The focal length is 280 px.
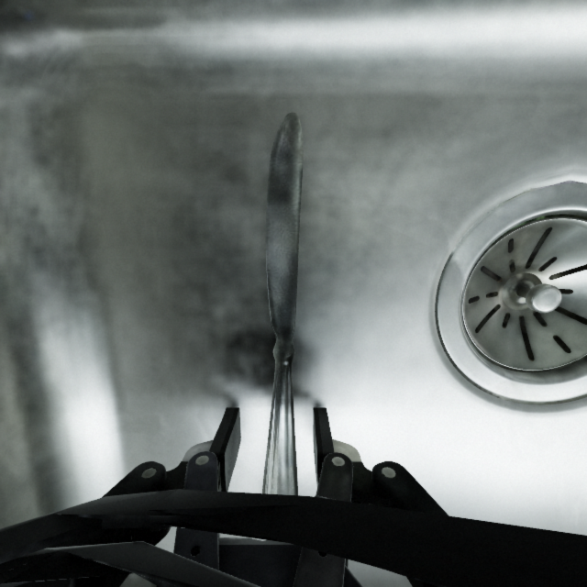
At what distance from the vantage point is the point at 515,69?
11.7 centimetres

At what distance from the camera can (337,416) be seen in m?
0.161

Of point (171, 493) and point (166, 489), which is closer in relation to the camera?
point (171, 493)

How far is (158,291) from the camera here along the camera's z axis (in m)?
0.152

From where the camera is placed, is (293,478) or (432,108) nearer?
(432,108)

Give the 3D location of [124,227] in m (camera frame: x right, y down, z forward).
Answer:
(-0.087, -0.034, 0.145)

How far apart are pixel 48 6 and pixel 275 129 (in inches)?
3.95

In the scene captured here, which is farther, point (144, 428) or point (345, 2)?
point (144, 428)

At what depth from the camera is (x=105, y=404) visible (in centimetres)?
16.7

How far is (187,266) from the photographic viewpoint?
14.8cm

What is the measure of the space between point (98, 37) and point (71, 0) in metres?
0.012

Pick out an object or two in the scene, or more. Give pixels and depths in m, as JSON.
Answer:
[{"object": "steel knife", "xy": [282, 163], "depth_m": 0.133}]

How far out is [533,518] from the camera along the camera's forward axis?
164 mm

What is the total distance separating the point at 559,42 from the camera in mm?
112

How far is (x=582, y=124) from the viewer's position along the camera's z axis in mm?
122

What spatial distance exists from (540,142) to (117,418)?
261 millimetres

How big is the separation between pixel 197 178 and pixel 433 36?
0.116 metres

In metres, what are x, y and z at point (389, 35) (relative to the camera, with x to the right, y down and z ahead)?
(0.039, -0.104, 0.114)
